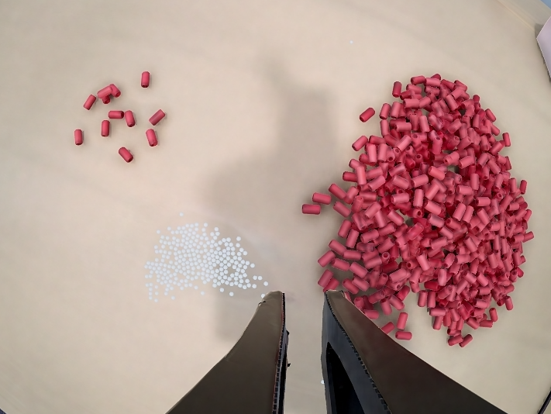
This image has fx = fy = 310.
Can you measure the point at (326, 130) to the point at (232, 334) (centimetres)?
13.9
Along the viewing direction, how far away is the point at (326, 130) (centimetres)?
18.5
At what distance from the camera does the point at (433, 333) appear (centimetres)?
18.0
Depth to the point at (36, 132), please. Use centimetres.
18.1
